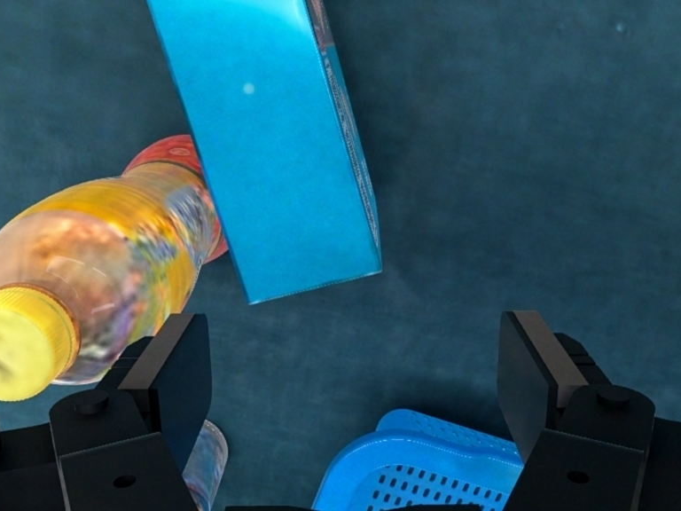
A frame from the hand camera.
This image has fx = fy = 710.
The surface at [172, 295] to the blue box at [240, 101], how far (cm)? Answer: 7.4 centimetres or so.
Identify whichever of the blue box at [240, 101] and the surface at [477, 142] lies farther from the camera. Answer: The surface at [477, 142] is farther.
What depth does the camera see the surface at [469, 198] at (cm)? Answer: 40.5 centimetres from the camera.
How far into the scene is the surface at [172, 295], counting from the camera (cm)? Answer: 25.2 centimetres or so.
What's nearer the camera in this picture, the surface at [618, 262] or the surface at [290, 77]? Answer: Should be the surface at [290, 77].
What's the z-distance of the surface at [191, 52] from the camera (cm)? Answer: Looks like 25.4 centimetres.
